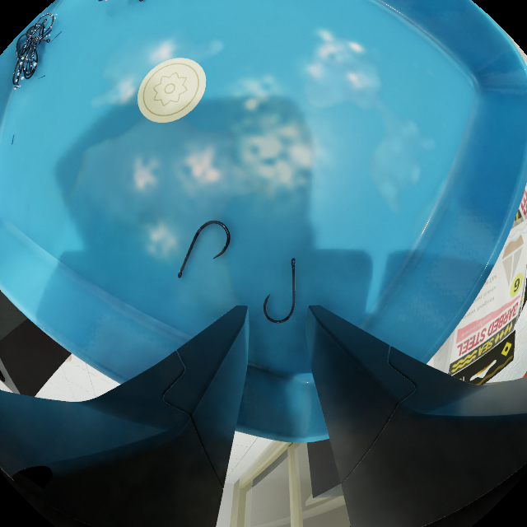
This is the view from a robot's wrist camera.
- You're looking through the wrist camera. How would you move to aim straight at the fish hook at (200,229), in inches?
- The in-plane displacement between the gripper axis and the fish hook at (200,229) amounts to 1.1 inches left and 1.2 inches up.
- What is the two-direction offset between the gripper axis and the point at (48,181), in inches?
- The sideways and vertical offset from the gripper's axis to the point at (48,181) is 4.3 inches left and 2.3 inches up.
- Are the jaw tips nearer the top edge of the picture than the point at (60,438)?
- Yes.
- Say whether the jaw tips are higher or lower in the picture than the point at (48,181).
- In the picture, the jaw tips appear lower than the point at (48,181).
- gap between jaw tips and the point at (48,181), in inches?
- The separation between the fingertips and the point at (48,181) measures 4.8 inches.
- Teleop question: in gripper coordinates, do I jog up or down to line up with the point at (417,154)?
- For pointing at the point at (417,154), the required vertical shift in the gripper's frame is up.
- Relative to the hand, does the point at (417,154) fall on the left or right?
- With the gripper as reference, the point at (417,154) sits to the right.
